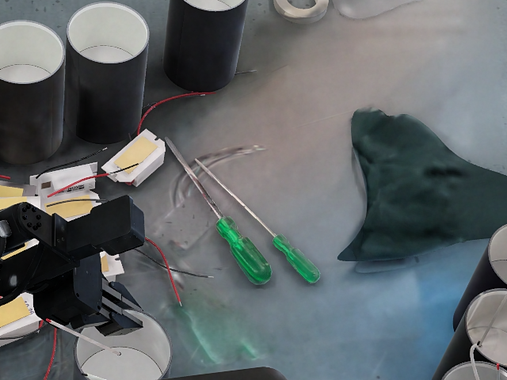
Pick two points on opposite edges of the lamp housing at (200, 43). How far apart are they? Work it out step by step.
Physical span ≈ 10.3 cm
Opposite edges: (164, 39), (240, 48)
Span in pixels = √((240 - 164)² + (48 - 39)²) = 77 px
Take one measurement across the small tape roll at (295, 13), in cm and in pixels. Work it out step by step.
Physical span ≈ 7.2 cm
Opposite edges: (277, 11), (326, 11)
Span in pixels = 326 - 277 = 49 px
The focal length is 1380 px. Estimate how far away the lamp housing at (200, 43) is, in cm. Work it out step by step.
Depth = focal length · physical span / span in pixels = 1380 · 10.3 / 77 = 184.6 cm
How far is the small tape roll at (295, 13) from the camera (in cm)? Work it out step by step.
Depth = focal length · physical span / span in pixels = 1380 · 7.2 / 49 = 202.8 cm
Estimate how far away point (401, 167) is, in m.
1.850
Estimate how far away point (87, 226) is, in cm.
135.4
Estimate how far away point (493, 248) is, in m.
1.682
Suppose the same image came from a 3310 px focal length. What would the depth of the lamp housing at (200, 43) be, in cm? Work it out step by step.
Depth = focal length · physical span / span in pixels = 3310 · 10.3 / 77 = 442.8 cm
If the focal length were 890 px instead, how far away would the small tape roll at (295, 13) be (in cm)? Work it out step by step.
Depth = focal length · physical span / span in pixels = 890 · 7.2 / 49 = 130.8 cm
